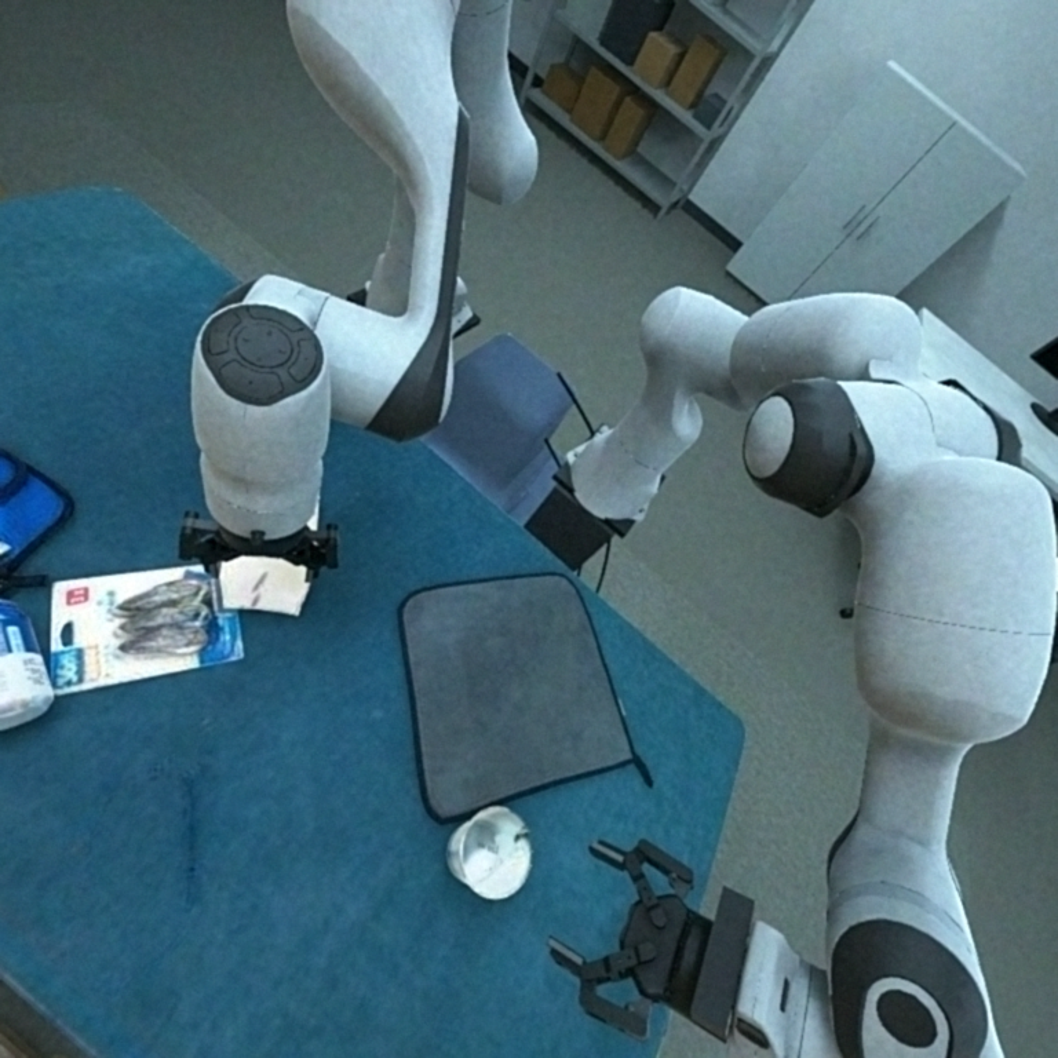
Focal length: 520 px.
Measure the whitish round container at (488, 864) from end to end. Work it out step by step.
Physical span ≈ 8.3 cm
Endpoints: (465, 823), (523, 882)
Span in the image = √((523 - 465)² + (882 - 823)²) = 83 px
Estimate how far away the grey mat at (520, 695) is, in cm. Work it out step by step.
Physical span ≈ 29.9 cm
Endpoints: (500, 576), (537, 793)
Span in the image = √((537 - 500)² + (793 - 576)²) = 220 px
Depth = focal length · physical span / span in the image = 520 · 29.9 / 220 = 70.7 cm
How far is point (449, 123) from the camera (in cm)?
37.8
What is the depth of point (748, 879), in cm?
147.4
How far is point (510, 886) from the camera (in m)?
0.537
